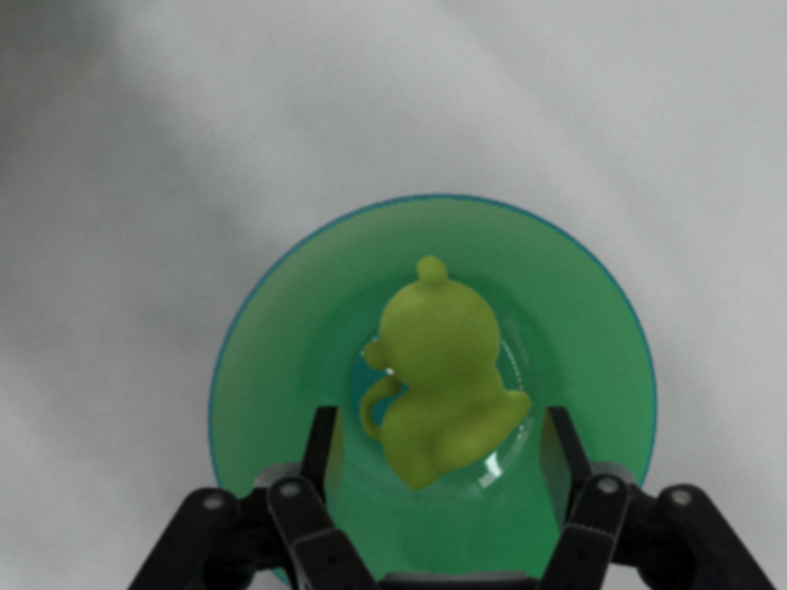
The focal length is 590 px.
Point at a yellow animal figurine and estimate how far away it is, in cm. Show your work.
Location: (439, 416)
Endpoints: (380, 327), (497, 444)
Size in the image = √((497 − 380)² + (444 − 327)²) = 165 px
Physical size ≈ 6.7 cm
Distance from the camera = focal length × physical size / size in the image = 590 × 6.7 / 165 = 24.0 cm
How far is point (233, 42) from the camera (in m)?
0.243
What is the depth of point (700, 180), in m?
0.268
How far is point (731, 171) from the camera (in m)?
0.269
